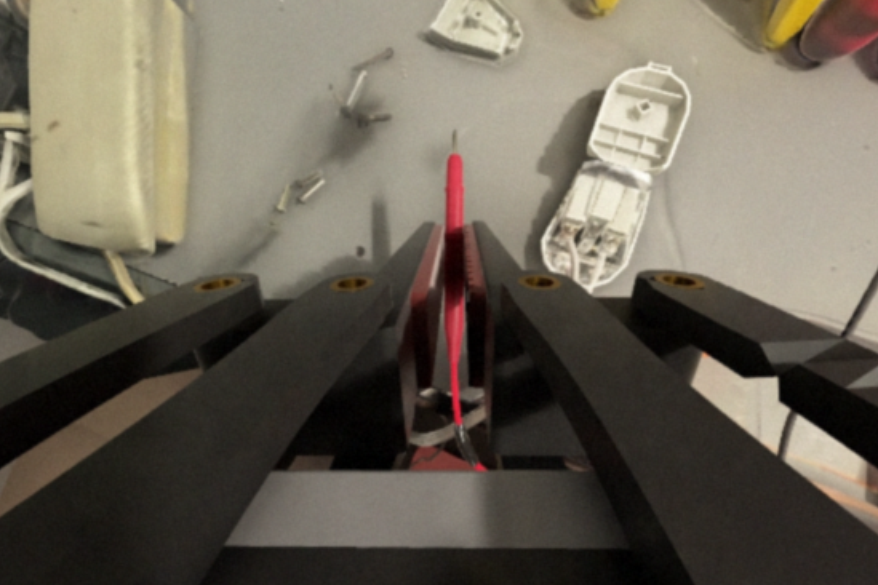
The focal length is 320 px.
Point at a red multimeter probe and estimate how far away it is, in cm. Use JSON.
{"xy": [458, 206], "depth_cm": 12.4}
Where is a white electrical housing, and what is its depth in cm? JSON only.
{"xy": [589, 205], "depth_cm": 15.5}
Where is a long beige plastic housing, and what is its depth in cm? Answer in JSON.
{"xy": [85, 45], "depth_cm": 12.8}
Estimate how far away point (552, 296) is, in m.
0.040
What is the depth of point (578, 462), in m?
0.197
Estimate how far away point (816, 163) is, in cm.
17.6
